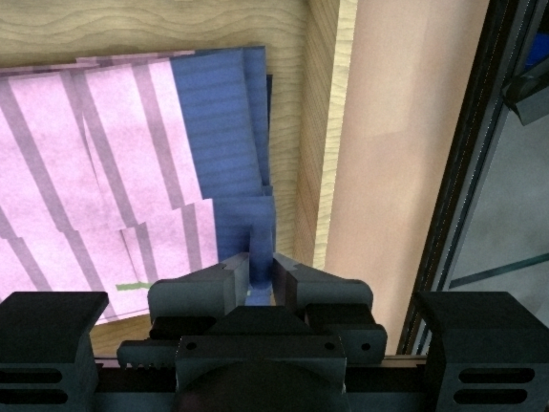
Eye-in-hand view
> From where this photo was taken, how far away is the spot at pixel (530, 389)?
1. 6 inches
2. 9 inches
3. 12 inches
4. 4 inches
4. 4 inches
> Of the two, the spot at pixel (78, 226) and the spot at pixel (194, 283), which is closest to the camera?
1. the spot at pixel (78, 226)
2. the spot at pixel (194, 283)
2. the spot at pixel (194, 283)
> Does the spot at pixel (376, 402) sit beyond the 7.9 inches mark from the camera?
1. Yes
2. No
2. No
